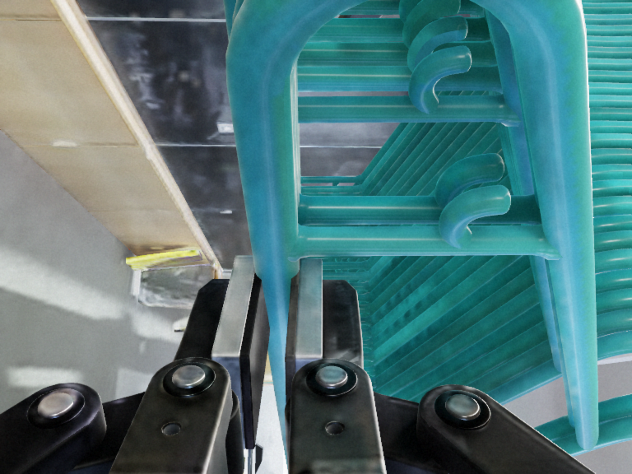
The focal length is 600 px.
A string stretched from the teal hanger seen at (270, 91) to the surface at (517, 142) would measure 74 millimeters.
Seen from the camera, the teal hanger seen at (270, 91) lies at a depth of 77 millimeters.
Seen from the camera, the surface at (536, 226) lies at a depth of 114 millimeters.
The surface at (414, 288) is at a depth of 376 millimeters.
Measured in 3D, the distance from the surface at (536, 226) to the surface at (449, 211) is 20 millimeters.
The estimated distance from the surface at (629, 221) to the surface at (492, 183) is 78 millimeters.
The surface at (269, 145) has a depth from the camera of 85 millimeters.
